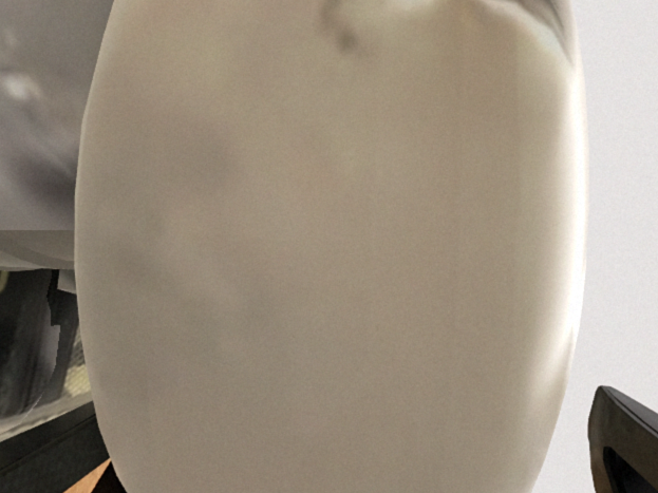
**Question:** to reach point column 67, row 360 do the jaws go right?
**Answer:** no

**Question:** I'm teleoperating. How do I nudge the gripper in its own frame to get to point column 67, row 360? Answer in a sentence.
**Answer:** Go 0.110m left, 0.024m down and 0.041m forward.

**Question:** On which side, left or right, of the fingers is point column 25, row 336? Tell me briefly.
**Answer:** Hmm, left.

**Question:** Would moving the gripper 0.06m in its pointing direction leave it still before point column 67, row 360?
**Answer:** no

